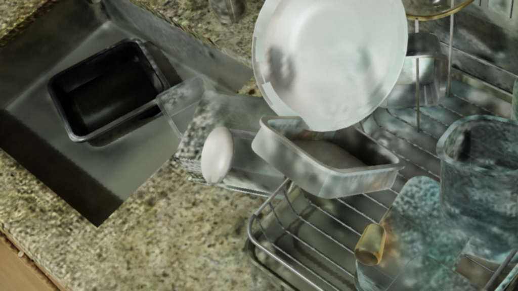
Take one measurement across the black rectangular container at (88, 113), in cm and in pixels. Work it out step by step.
Actual span ≈ 20.8 cm
Edges: (59, 116), (157, 66)
Apparent span = √((157 - 59)² + (116 - 66)²) = 110 px
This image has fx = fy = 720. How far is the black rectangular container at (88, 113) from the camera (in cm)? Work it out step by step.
Distance = focal length × actual span / apparent span = 720 × 20.8 / 110 = 136.1 cm
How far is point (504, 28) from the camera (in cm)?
97.4
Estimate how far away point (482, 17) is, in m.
0.988
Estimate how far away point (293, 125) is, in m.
0.896
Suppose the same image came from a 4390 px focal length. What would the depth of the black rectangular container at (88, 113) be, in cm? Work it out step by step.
Distance = focal length × actual span / apparent span = 4390 × 20.8 / 110 = 830.1 cm
